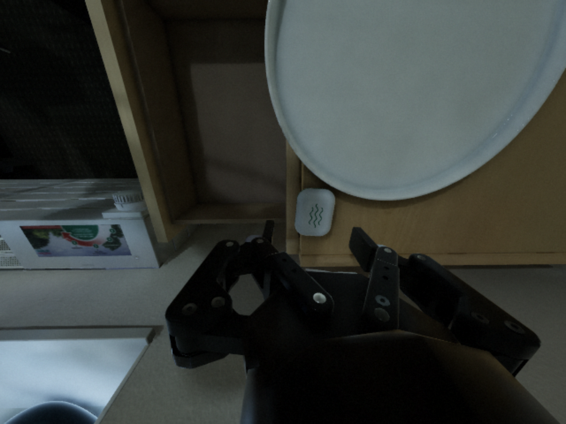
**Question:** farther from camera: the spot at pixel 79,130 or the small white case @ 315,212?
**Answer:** the spot at pixel 79,130

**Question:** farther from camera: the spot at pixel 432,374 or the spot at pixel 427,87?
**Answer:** the spot at pixel 427,87

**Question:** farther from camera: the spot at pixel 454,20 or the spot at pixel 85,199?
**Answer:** the spot at pixel 85,199

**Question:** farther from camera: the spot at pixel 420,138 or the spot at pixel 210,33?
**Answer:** the spot at pixel 210,33

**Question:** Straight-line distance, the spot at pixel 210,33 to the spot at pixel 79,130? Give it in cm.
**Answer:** 100.1 cm

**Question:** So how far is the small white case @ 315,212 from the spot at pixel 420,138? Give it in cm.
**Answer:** 13.4 cm

